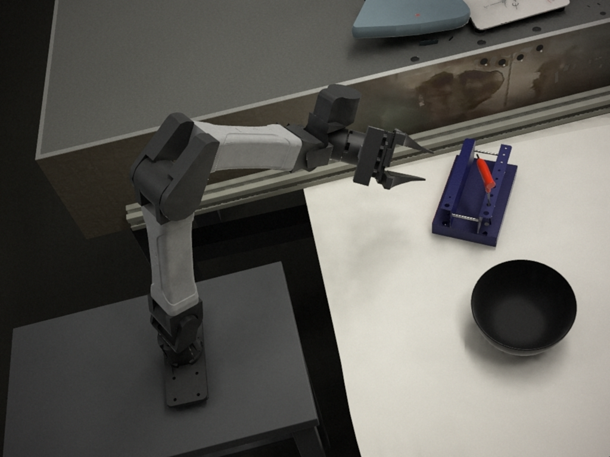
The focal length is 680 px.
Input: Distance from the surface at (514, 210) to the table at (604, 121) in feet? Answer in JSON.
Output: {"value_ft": 1.0}
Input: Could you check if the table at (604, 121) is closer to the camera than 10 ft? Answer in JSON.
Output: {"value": true}
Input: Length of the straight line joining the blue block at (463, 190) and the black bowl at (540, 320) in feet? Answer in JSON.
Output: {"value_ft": 1.0}
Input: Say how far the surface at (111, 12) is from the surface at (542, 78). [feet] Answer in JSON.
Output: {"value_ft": 3.2}
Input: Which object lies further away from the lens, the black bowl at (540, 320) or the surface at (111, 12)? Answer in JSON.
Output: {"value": "surface at (111, 12)"}
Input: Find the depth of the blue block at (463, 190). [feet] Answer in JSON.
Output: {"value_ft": 4.3}
